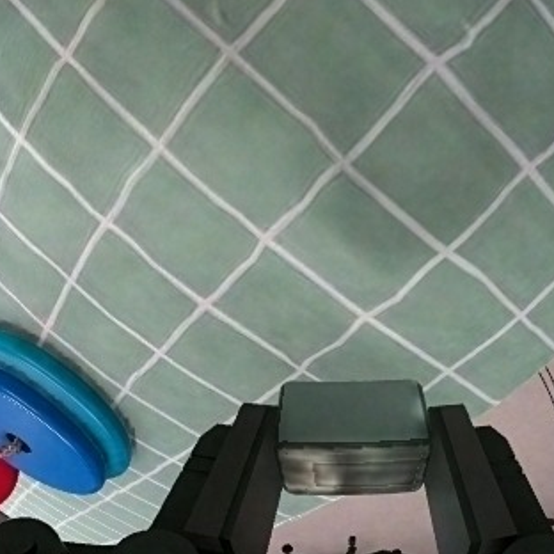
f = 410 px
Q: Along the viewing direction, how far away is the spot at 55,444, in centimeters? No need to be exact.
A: Along the camera's viewing axis, the spot at 55,444 is 19 cm out.
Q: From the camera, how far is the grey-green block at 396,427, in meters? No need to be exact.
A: Looking through the camera, the grey-green block at 396,427 is about 0.08 m away.
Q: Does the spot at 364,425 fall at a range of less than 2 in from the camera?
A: Nope.
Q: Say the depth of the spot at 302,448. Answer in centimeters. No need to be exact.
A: The distance from the camera to the spot at 302,448 is 8 cm.
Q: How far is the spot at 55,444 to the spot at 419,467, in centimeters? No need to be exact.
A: The estimated distance from the spot at 419,467 to the spot at 55,444 is 19 cm.
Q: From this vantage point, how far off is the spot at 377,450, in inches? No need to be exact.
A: Seen from the camera, the spot at 377,450 lies at a depth of 3 in.
